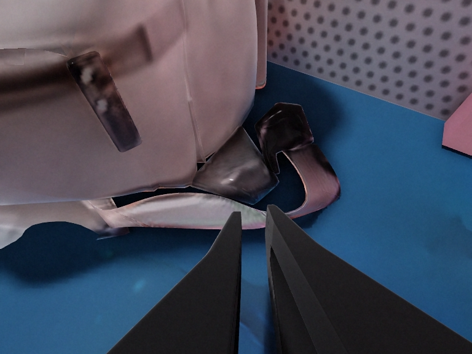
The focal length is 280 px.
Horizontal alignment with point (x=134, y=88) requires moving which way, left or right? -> Left.
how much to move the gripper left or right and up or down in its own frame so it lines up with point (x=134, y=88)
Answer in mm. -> Left 42 mm, then up 42 mm.
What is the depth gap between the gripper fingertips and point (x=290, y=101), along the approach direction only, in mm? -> 145 mm.
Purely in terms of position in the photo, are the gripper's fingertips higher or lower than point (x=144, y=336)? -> Higher.
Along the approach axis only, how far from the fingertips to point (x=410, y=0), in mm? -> 130 mm.
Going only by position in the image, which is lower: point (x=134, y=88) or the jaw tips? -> The jaw tips.
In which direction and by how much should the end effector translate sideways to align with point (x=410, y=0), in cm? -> Right 10.5 cm.
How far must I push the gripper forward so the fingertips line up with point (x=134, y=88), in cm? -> 2.2 cm.
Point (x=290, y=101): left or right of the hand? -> Right.
